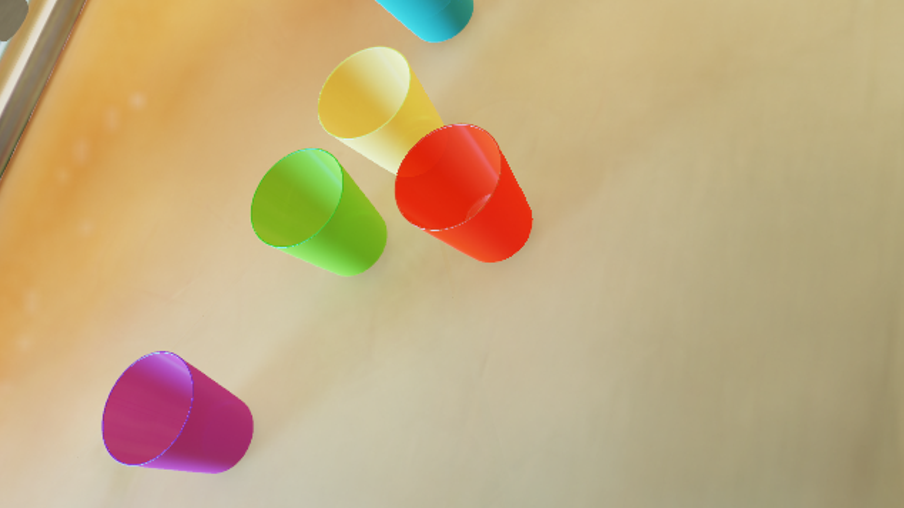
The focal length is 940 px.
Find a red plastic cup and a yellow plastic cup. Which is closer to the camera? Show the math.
Red plastic cup: pixel (485, 213), depth ~ 58.8 cm
Yellow plastic cup: pixel (388, 100), depth ~ 73.4 cm
Compare the depths: 58.8 < 73.4
Closer to the camera: red plastic cup
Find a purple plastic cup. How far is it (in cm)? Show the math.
Location: (167, 404)
Edges: (105, 404), (252, 419)
Span in pixels = sqrt((252 - 105)**2 + (419 - 404)**2) = 148 px
Physical span ~ 10.1 cm
Depth = focal length * physical span / span in pixels = 940 * 10.1 / 148 = 64.1 cm
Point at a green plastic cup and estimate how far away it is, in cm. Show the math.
Location: (290, 203)
Edges: (268, 169), (367, 268)
Span in pixels = sqrt((367 - 268)**2 + (268 - 169)**2) = 140 px
Physical span ~ 10.2 cm
Depth = focal length * physical span / span in pixels = 940 * 10.2 / 140 = 68.5 cm
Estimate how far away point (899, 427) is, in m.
0.506
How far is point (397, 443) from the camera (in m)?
0.633
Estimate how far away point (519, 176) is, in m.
0.687
